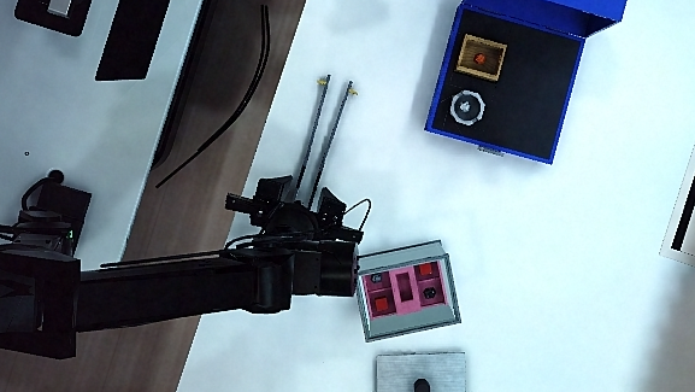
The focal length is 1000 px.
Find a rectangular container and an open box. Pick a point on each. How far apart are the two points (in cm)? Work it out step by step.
Rectangular container: pixel (417, 253), depth ≈ 125.0 cm
Open box: pixel (476, 45), depth ≈ 128.2 cm
Difference across the image ≈ 27.3 cm
Depth difference = 128.2 − 125.0 = 3.2 cm
Distance = √(difference across the image² + depth difference²) = √(27.3² + 3.2²) = 27.5 cm
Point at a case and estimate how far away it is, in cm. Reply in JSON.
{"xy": [588, 10], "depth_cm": 111.7}
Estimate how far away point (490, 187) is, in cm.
132.7
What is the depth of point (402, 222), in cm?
131.8
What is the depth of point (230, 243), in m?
1.031
